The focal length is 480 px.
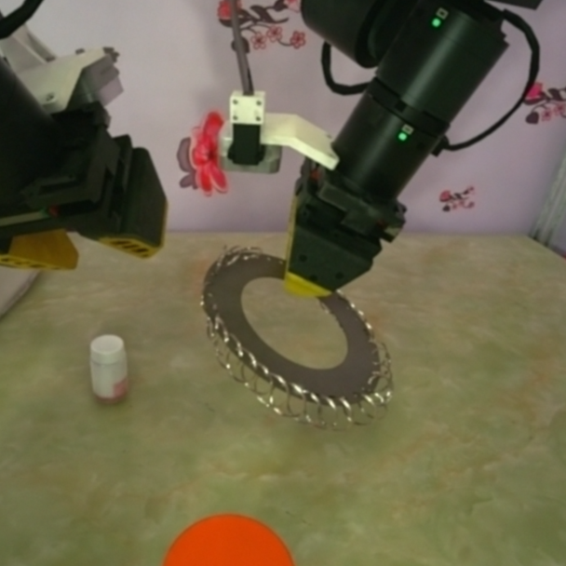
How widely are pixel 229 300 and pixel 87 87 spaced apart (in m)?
0.150

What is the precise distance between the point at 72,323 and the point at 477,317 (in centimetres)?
46.4

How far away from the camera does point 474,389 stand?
18.44 inches

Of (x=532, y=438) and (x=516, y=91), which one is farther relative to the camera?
(x=516, y=91)

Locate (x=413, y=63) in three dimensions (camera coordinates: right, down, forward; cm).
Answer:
(7.1, -12.0, 27.3)

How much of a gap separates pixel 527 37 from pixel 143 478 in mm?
357

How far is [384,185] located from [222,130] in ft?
0.366

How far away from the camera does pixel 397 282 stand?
0.651 m

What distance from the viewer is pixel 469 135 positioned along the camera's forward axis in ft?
2.562

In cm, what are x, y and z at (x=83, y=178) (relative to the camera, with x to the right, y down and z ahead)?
(-9.4, -4.9, 22.2)

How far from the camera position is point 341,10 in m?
0.298

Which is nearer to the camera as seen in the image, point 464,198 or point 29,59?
point 29,59

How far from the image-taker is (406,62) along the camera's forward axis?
0.904ft

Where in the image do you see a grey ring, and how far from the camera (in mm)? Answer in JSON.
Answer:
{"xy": [293, 377], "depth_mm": 288}

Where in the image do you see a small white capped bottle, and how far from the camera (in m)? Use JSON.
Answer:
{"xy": [116, 385], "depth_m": 0.381}

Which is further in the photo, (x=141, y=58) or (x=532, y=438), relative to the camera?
(x=141, y=58)

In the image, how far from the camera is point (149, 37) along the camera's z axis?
0.609 meters

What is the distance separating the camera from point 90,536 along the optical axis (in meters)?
0.287

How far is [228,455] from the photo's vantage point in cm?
35.7
